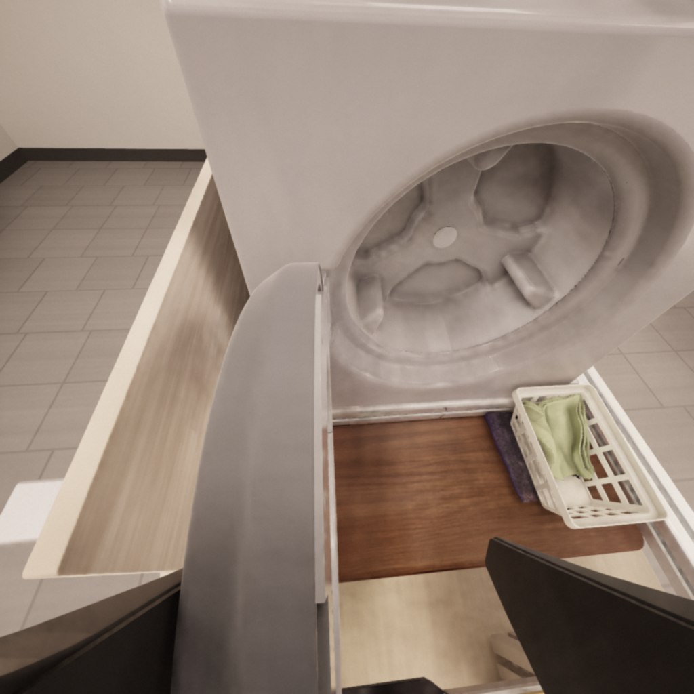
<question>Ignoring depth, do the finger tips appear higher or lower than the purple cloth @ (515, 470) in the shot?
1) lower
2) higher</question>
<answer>1</answer>
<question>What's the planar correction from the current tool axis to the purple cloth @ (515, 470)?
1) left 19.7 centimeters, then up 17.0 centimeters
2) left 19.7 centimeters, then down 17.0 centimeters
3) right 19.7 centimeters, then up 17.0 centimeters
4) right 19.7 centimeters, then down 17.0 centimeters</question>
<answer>4</answer>
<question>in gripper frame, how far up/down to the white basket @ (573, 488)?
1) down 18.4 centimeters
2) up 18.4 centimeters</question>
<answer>1</answer>
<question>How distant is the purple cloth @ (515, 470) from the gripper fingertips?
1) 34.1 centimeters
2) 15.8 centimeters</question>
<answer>1</answer>
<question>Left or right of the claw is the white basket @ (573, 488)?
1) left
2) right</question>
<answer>2</answer>
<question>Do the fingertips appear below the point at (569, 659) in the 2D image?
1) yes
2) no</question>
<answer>2</answer>
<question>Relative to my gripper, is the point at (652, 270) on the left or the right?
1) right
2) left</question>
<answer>1</answer>
